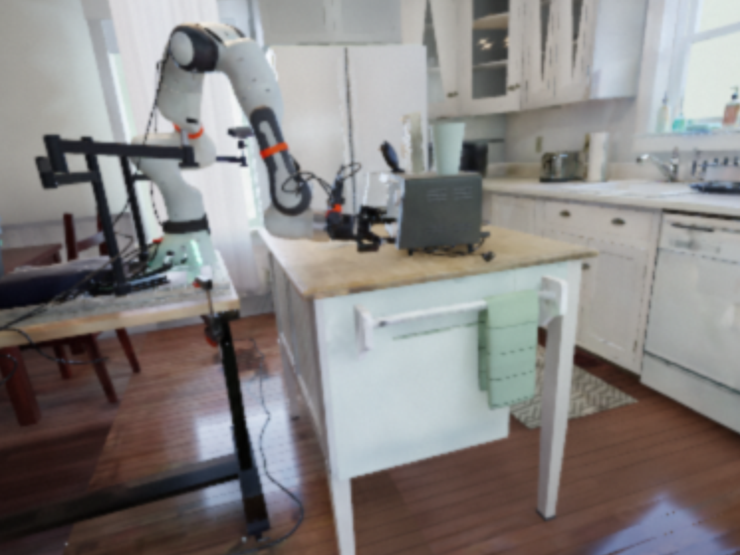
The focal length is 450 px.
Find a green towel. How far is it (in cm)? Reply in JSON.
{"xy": [516, 326], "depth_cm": 113.0}
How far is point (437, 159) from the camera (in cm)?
122.3
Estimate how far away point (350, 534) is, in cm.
125.6
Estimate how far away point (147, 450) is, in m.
2.001
